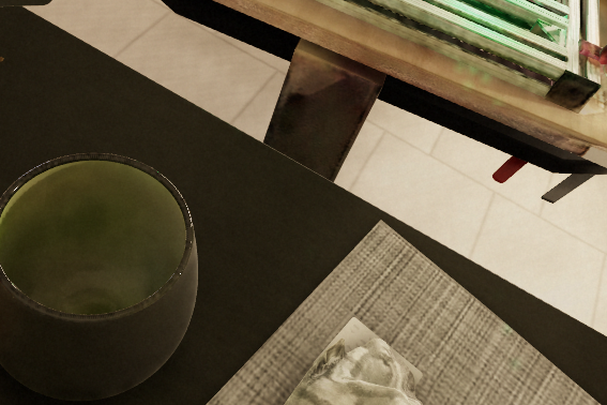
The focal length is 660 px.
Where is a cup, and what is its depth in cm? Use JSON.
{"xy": [44, 251], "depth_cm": 36.7}
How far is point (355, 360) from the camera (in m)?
0.386
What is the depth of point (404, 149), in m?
1.590
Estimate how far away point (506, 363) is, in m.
0.446
